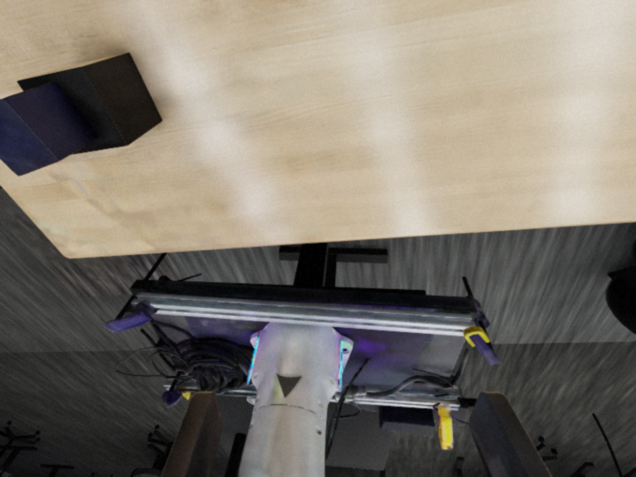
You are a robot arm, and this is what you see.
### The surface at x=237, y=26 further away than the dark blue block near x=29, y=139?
yep

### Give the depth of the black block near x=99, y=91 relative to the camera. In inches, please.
10.3

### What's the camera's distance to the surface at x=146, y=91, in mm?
318

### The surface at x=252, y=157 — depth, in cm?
35.7

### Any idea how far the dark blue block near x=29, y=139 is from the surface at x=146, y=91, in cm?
11.9

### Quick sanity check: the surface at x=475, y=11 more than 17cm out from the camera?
yep

